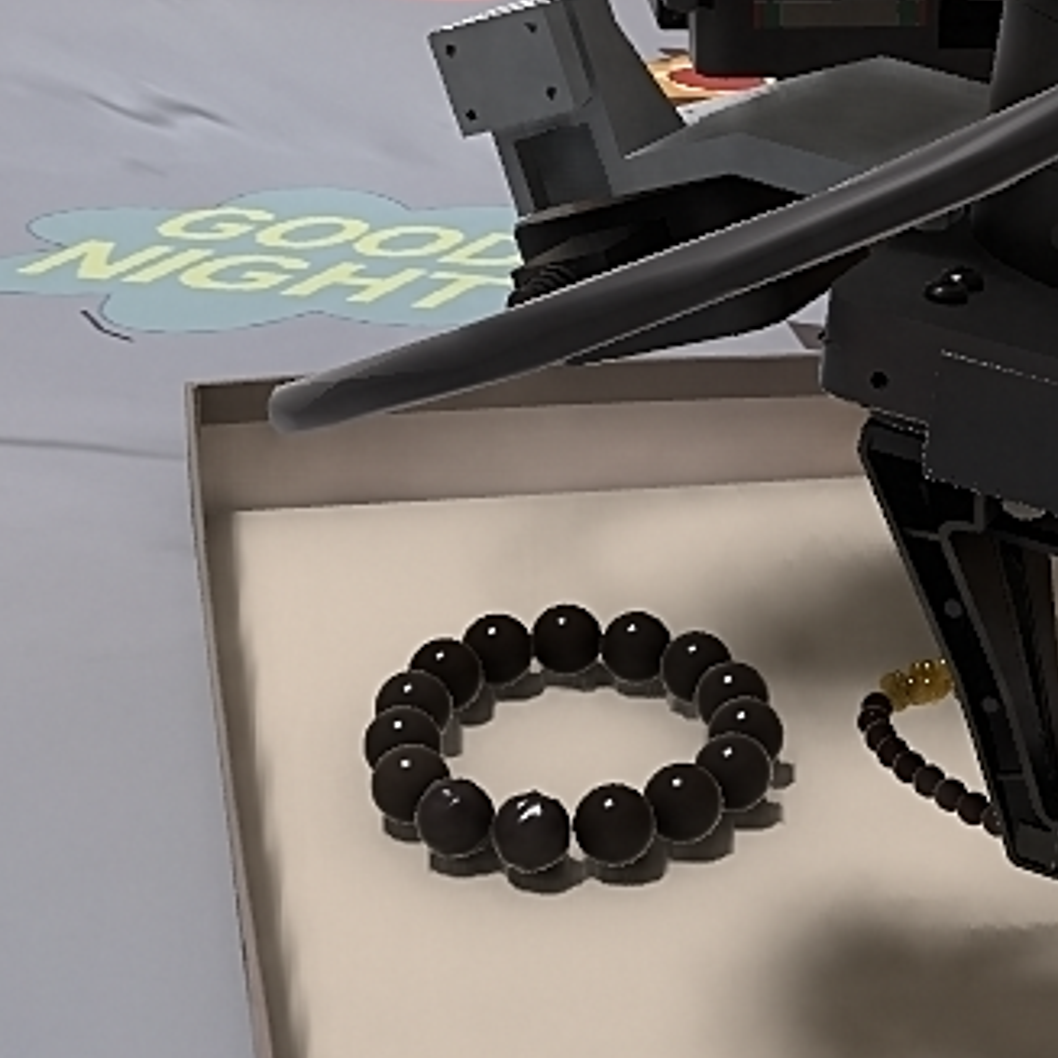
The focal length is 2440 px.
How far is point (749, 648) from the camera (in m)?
0.542
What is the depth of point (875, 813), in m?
0.485
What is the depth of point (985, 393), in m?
0.303
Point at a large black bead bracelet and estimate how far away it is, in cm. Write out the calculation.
Location: (700, 671)
Edge pixels: (362, 753), (779, 721)
Size in the image = sqrt((779 - 362)^2 + (753 - 721)^2) = 418 px
True size: about 8.2 cm
Distance = focal length * true size / size in the image = 2440 * 8.2 / 418 = 47.9 cm
